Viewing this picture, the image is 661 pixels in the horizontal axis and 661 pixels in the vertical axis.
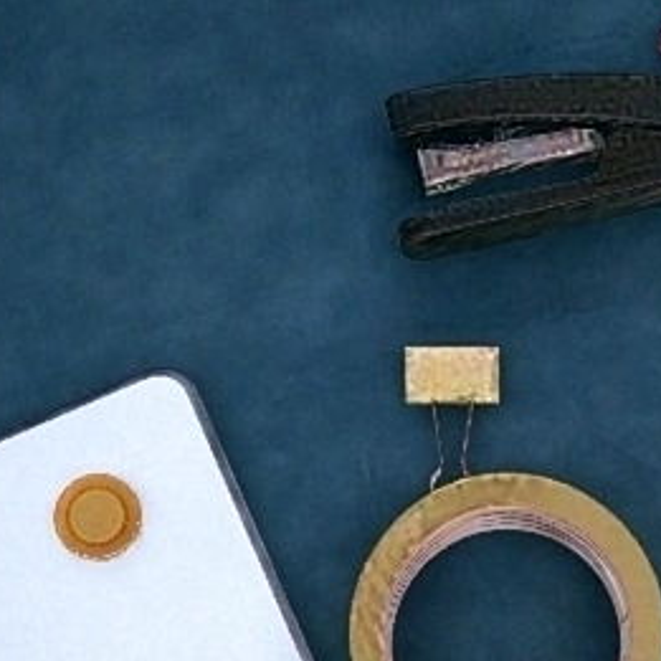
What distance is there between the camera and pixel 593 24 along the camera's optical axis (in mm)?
637

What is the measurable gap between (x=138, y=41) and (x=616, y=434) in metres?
0.223

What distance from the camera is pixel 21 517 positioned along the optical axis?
608 mm

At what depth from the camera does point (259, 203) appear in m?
0.632

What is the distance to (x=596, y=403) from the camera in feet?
1.991

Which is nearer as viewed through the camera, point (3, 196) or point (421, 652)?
point (421, 652)

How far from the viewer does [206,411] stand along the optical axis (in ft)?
2.017

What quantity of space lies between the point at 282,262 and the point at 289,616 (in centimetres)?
12.5

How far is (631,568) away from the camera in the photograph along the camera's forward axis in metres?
0.542

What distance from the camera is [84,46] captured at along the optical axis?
650 mm

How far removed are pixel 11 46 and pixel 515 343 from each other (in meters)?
0.212

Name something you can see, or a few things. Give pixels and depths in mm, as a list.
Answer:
- yellow binder clip (436, 371): 603 mm
- black stapler (507, 115): 604 mm
- orange magnet (105, 507): 600 mm

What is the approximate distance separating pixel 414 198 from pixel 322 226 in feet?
0.111

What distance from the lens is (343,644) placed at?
595 millimetres

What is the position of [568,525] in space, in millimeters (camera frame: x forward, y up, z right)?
(550, -61, 75)

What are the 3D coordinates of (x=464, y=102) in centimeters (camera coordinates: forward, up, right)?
(60.6, 7.8, 4.6)

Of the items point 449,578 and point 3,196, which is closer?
point 449,578
